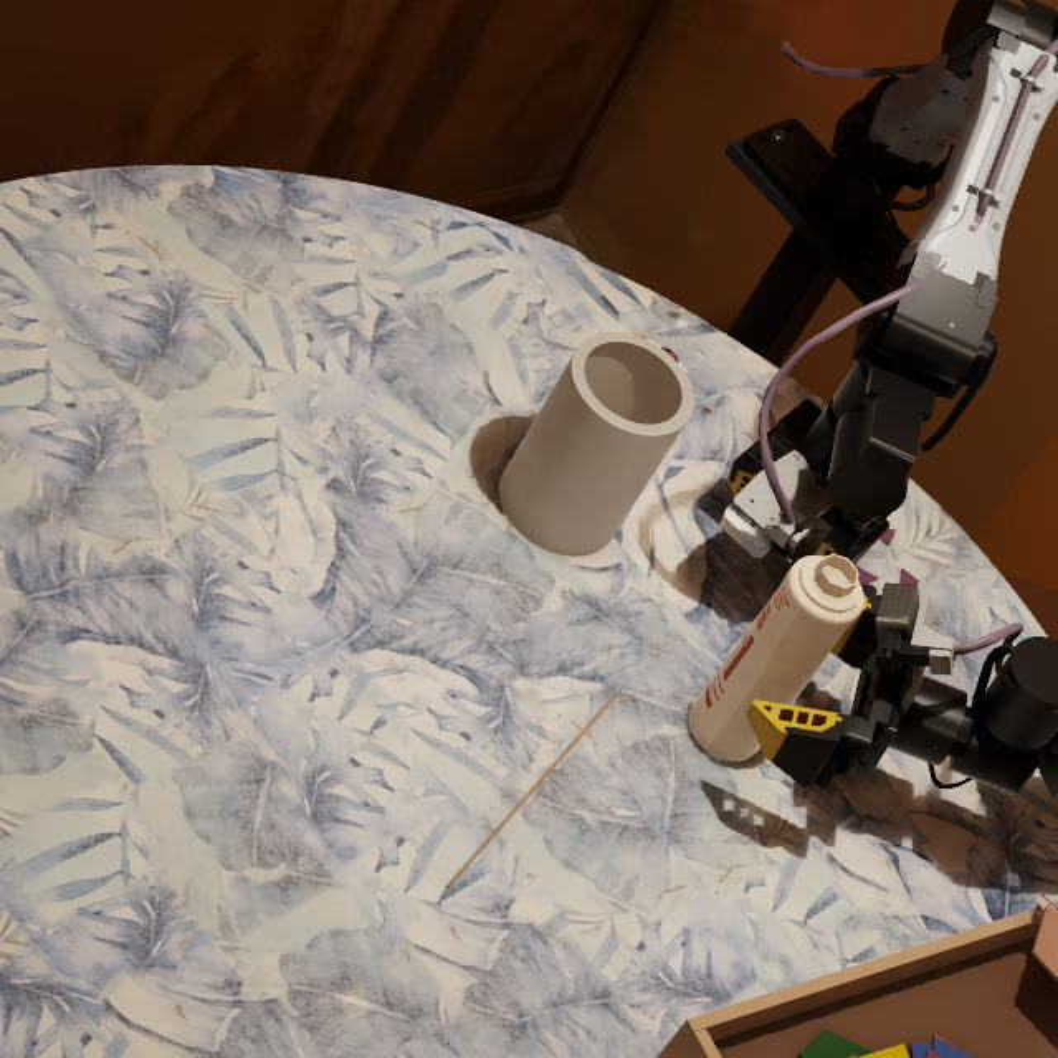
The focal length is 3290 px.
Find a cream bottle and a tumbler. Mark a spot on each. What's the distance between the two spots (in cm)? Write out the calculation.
Cream bottle: pixel (746, 676), depth ≈ 232.7 cm
Tumbler: pixel (610, 394), depth ≈ 245.2 cm
Difference in the image plane ≈ 22.5 cm
Depth difference = 245.2 − 232.7 = 12.5 cm
Total distance = √(difference in the image plane² + depth difference²) = √(22.5² + 12.5²) = 25.7 cm
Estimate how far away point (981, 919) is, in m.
2.388
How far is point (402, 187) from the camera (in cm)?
360.7
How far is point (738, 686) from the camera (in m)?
2.336
